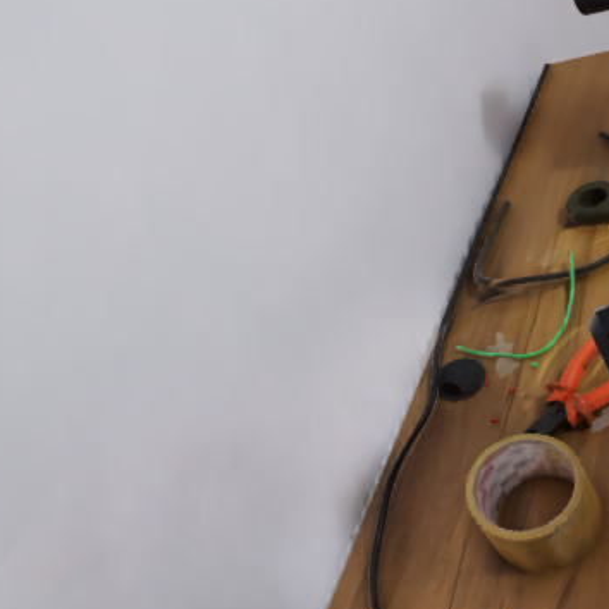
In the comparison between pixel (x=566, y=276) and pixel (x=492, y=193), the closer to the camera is pixel (x=566, y=276).
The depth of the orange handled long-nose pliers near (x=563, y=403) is 74 centimeters.
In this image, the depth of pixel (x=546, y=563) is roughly 65 centimeters.
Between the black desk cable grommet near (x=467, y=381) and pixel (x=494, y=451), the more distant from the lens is the black desk cable grommet near (x=467, y=381).
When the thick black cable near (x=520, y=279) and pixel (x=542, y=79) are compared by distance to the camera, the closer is the thick black cable near (x=520, y=279).
